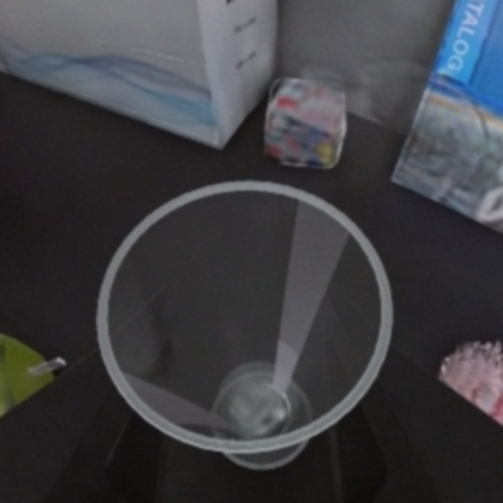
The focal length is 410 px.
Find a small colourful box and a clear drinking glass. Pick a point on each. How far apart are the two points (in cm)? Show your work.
Small colourful box: at (308, 136), depth: about 23.4 cm
Clear drinking glass: at (194, 325), depth: about 10.3 cm
Offset across the image: about 8.9 cm
Depth offset = 23.4 - 10.3 = 13.1 cm
Distance = sqrt(offset across the image^2 + depth offset^2) = sqrt(8.9^2 + 13.1^2) = 15.8 cm
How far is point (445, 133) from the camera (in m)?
0.22
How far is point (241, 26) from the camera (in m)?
0.22
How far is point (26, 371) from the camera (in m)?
0.15
